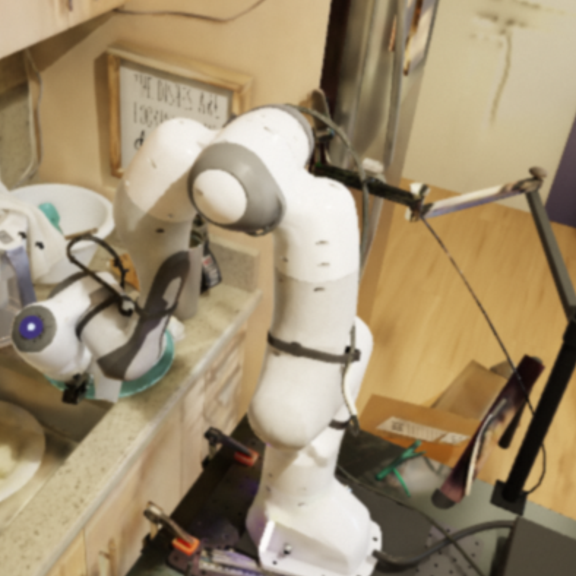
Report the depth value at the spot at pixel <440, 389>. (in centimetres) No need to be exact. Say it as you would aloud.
Two hundred ninety centimetres
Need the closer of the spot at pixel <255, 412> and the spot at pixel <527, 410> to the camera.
The spot at pixel <255, 412>
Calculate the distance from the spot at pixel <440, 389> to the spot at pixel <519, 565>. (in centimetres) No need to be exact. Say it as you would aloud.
One hundred sixty-nine centimetres
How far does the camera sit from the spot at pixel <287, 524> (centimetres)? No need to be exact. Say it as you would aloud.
One hundred nineteen centimetres
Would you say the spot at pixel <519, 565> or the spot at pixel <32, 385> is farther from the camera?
The spot at pixel <32, 385>
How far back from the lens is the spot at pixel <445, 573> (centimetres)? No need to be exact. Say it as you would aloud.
One hundred twenty-nine centimetres
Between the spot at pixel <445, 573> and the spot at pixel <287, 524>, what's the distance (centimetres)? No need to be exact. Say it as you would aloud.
Thirty centimetres
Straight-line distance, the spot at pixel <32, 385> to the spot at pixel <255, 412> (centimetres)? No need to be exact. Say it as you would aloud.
Seventy centimetres
